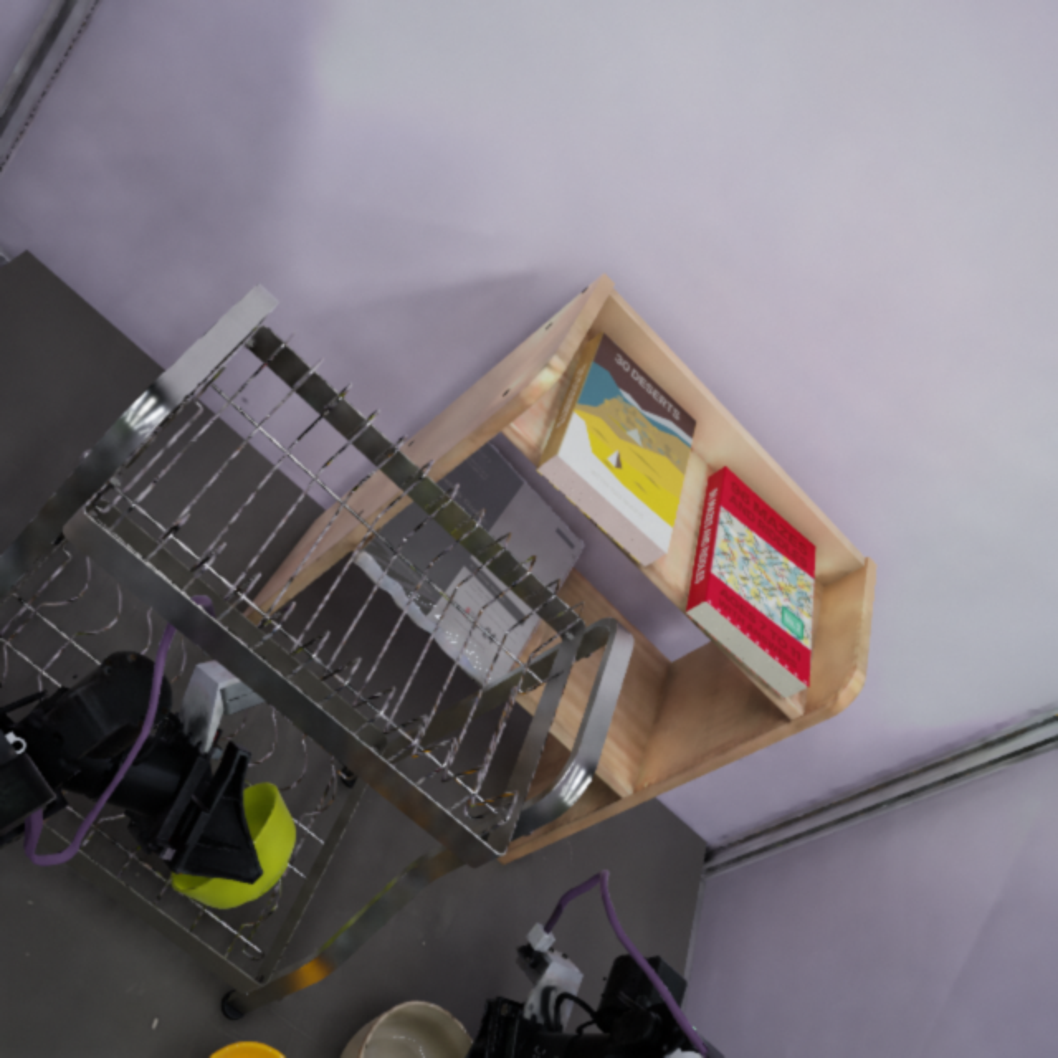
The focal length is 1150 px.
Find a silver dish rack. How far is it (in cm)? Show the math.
Position in the image: (91, 483)
Endpoints: (67, 479), (473, 867)
Size in pixels = sqrt((473 - 67)**2 + (867 - 479)**2) = 562 px
Physical size ~ 37.7 cm
Distance = focal length * physical size / size in pixels = 1150 * 37.7 / 562 = 77.1 cm
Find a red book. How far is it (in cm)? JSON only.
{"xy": [741, 605], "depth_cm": 99.0}
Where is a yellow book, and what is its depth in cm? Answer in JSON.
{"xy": [635, 435], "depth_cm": 100.5}
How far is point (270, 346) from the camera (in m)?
0.889
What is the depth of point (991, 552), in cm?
118.0
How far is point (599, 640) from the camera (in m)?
0.960
